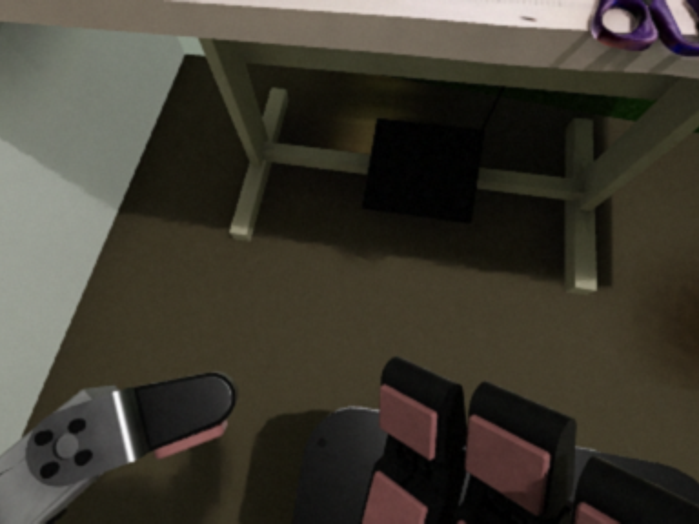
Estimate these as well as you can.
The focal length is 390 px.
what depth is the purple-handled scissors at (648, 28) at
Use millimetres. 331 mm
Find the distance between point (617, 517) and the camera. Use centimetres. 9.9 cm
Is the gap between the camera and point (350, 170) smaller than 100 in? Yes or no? Yes
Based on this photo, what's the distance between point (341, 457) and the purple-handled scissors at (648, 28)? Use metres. 0.556 m
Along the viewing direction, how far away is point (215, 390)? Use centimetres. 11.5 cm
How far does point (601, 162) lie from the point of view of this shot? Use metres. 0.997 m
